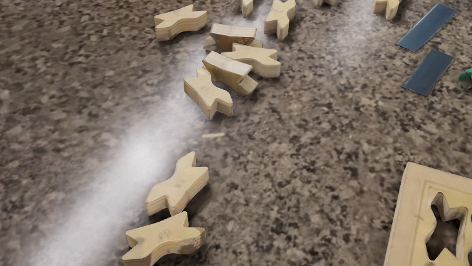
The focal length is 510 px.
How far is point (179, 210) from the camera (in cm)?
38.3
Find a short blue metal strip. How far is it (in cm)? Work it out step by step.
Position in the image: (418, 79)
Opposite edges: (418, 65), (438, 80)
Size in the image = sqrt((438 - 418)^2 + (80 - 65)^2) = 25 px
True size ≈ 2.6 cm
Distance from the camera = focal length * true size / size in the image = 510 * 2.6 / 25 = 53.0 cm
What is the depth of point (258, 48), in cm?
49.8
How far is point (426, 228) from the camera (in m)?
0.360
